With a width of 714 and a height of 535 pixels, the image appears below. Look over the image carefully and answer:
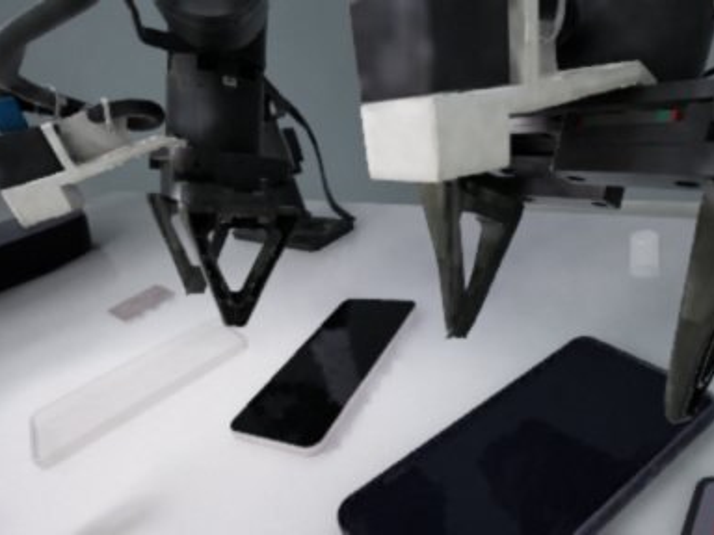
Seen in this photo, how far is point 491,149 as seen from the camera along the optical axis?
11.1 centimetres

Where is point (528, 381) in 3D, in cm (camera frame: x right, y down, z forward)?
(9.2, 6.1, 23.2)

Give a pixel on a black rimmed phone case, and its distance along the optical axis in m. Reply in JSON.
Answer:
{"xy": [640, 478], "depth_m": 0.168}

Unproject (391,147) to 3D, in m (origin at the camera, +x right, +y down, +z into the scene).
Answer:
(0.009, -0.031, 0.116)

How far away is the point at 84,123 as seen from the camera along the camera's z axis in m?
0.26

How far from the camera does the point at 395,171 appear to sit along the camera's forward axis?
11.8 cm

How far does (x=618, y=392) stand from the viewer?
20.8 centimetres

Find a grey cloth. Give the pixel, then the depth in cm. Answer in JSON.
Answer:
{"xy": [131, 311], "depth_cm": 51.1}

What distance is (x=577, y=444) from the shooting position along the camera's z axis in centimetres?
19.0

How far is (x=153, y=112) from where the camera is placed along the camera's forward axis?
0.919 ft

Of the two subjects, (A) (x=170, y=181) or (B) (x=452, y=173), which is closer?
(B) (x=452, y=173)

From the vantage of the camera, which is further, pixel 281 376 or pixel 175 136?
pixel 281 376

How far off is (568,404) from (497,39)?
17.5 cm

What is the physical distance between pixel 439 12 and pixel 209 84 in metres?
0.20

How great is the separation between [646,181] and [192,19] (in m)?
0.20

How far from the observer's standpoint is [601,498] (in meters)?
0.17

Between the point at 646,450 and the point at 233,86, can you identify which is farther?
the point at 233,86

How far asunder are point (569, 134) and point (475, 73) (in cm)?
6.2

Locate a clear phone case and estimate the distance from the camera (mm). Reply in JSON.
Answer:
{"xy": [51, 431], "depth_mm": 345}

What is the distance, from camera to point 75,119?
0.26 m

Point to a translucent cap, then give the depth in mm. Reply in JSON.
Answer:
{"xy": [638, 257], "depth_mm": 293}

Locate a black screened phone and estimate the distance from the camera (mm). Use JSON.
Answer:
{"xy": [326, 363], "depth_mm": 307}
